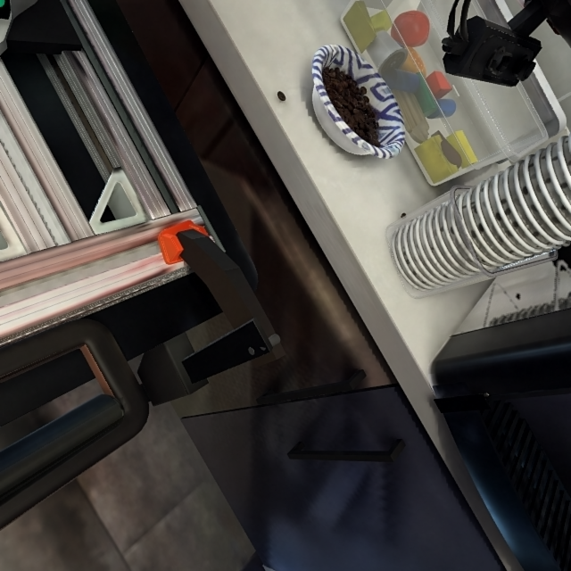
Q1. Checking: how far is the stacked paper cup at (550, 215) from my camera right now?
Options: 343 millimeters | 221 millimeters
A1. 343 millimeters

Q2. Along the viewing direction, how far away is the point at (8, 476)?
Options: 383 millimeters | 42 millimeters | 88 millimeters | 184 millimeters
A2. 184 millimeters

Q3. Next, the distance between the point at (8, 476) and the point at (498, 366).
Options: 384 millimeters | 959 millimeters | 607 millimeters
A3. 384 millimeters

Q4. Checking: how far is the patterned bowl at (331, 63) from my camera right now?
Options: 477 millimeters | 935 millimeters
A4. 477 millimeters

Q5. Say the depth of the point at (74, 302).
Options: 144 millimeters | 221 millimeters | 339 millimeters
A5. 221 millimeters

